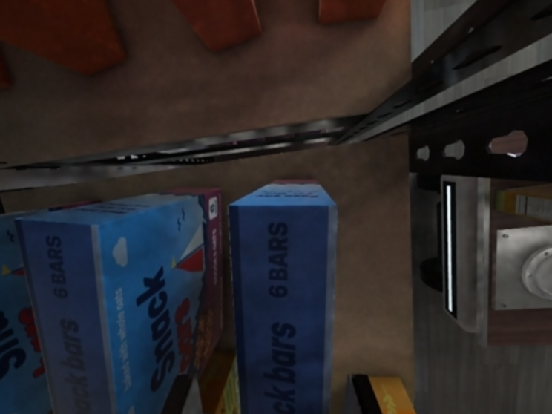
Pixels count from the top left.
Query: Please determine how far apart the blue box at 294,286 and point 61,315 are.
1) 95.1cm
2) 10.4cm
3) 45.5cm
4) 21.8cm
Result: 2
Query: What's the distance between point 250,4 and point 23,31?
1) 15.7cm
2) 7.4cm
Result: 1
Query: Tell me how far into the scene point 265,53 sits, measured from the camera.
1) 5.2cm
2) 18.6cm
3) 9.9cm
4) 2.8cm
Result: 2
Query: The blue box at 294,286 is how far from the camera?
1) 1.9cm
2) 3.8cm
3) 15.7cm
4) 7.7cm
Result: 4
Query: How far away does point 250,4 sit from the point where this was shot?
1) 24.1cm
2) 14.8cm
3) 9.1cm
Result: 2
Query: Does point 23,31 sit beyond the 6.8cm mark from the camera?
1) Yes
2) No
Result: 1
